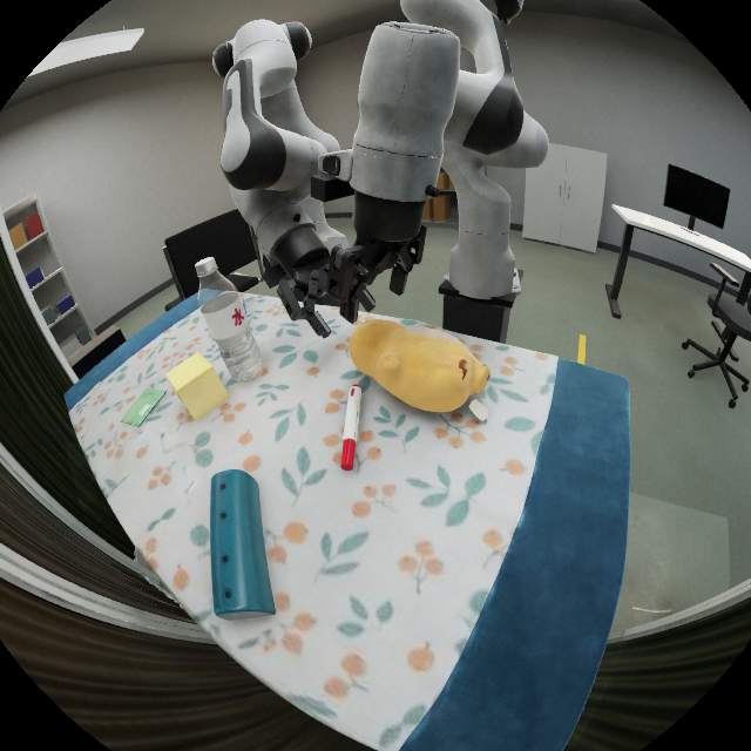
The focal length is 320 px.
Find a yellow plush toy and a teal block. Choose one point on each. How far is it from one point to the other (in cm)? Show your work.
Yellow plush toy: pixel (383, 351), depth ≈ 40.2 cm
Teal block: pixel (228, 507), depth ≈ 29.1 cm
Gap across the image ≈ 23.8 cm
Depth gap = 40.2 - 29.1 = 11.1 cm
Distance = √(gap across the image² + depth gap²) = √(23.8² + 11.1²) = 26.3 cm
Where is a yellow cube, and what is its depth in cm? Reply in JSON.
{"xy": [204, 392], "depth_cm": 44.9}
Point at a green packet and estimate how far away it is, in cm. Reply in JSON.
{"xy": [147, 398], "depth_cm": 50.7}
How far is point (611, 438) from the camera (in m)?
0.34
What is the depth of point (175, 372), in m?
0.45
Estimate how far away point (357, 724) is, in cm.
14.9
